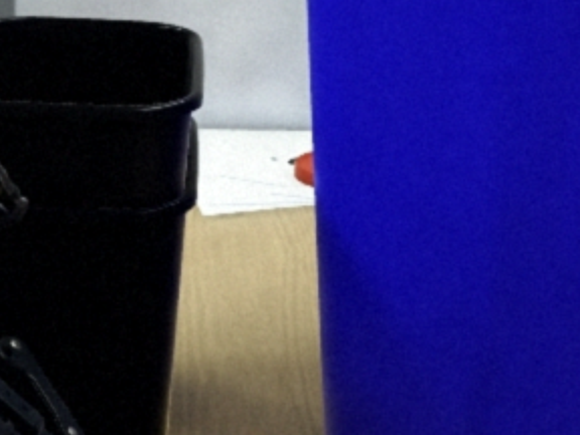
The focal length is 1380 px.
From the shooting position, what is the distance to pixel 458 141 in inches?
23.02

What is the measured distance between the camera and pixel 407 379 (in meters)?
0.644

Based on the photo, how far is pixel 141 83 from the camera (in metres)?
0.781

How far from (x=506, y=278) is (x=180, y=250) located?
15.5 centimetres

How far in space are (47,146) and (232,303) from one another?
34.8cm

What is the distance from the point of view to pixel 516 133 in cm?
56.5

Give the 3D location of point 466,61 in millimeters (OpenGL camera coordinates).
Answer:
(72, 64, -570)

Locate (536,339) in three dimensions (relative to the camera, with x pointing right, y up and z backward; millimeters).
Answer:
(106, -52, -598)

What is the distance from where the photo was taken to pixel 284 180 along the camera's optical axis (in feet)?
3.906

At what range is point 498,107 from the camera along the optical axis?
566 millimetres

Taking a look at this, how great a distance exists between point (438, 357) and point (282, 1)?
0.735 meters

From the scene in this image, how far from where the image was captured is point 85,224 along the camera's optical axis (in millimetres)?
615

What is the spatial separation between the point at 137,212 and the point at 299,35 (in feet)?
2.398

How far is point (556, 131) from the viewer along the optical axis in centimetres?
55.9

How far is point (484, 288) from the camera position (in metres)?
0.597

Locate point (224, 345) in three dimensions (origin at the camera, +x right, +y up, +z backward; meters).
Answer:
(-0.041, -0.081, -0.867)
